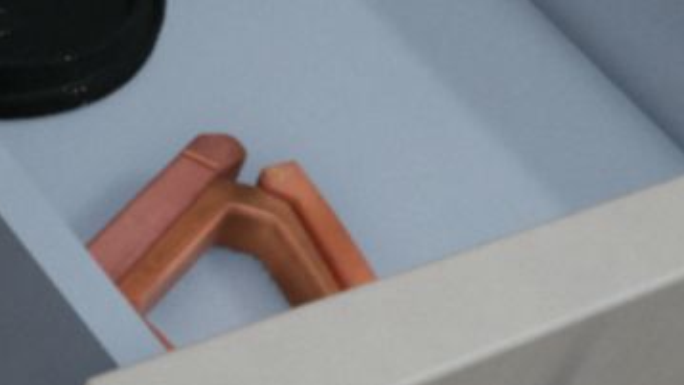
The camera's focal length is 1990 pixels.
Relative to point x=487, y=366, point x=418, y=2 is further back by 22.6 centimetres.
The camera's distance to point x=416, y=236 comes out to 44.8 centimetres.
The z-distance from the camera to point x=560, y=299 is 30.5 centimetres.
Looking through the camera, point x=286, y=102 is about 46.7 centimetres away.
